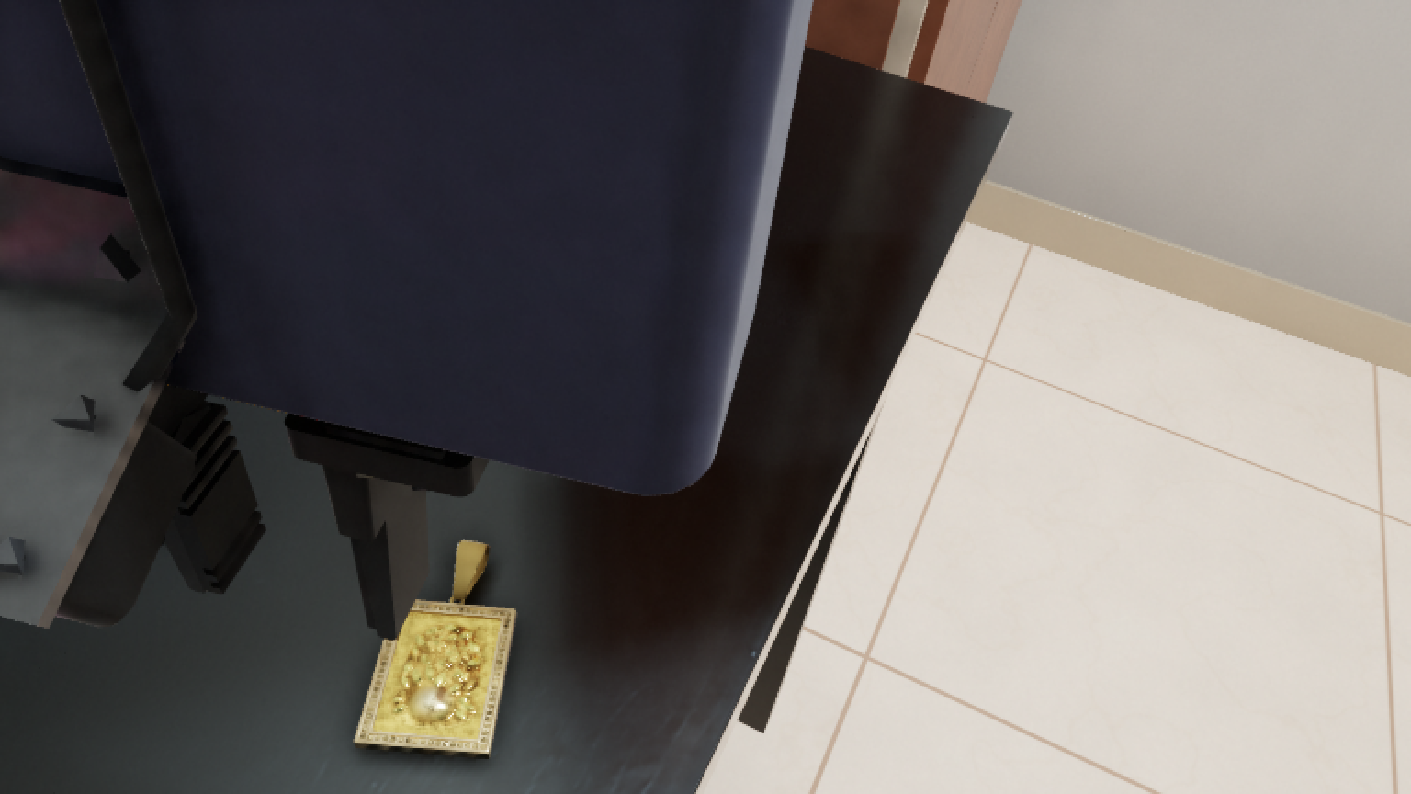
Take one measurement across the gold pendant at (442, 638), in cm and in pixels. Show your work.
Physical span ≈ 6.8 cm
Edge pixels: (421, 753), (461, 540)
Span in the image = √((461 - 421)² + (753 - 540)²) = 217 px
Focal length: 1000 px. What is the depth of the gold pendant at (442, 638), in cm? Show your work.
Distance from the camera = focal length · physical span / span in the image = 1000 · 6.8 / 217 = 31.3 cm
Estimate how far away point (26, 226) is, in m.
0.11
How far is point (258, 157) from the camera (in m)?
0.10
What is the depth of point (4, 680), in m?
0.28
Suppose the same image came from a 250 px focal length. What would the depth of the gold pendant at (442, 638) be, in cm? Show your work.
Distance from the camera = focal length · physical span / span in the image = 250 · 6.8 / 217 = 7.8 cm
